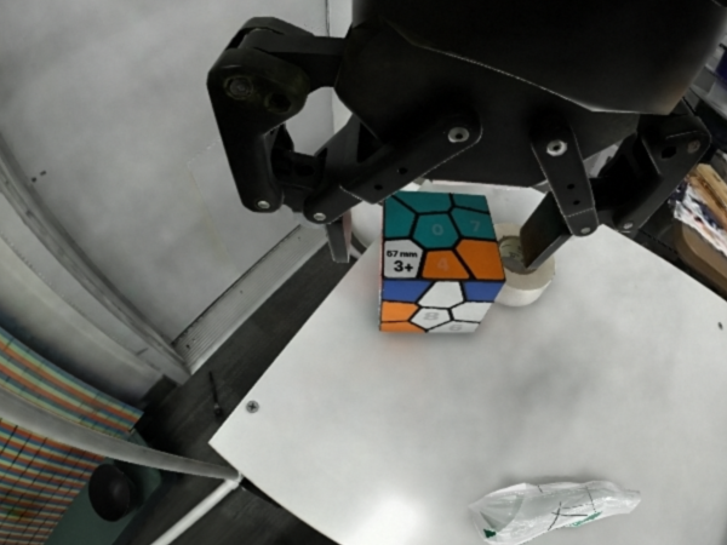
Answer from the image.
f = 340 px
Say whether the spot at pixel (637, 291) is less than 0.083 m from the pincer tips. Yes or no? -> no
Which way should the end effector shift to line up with the spot at pixel (459, 464), left or right? -> right
The spot at pixel (652, 299), left or right of the fingertips, and how much in m? Number only. Positive means right. -> +0.189
Find the distance between the spot at pixel (652, 299) and the camera. Report lengths in m. Number only. -> 0.206
How much farther forward along the gripper's pointing direction is the spot at pixel (459, 464) than the fingertips in m? Number only. -> 0.024
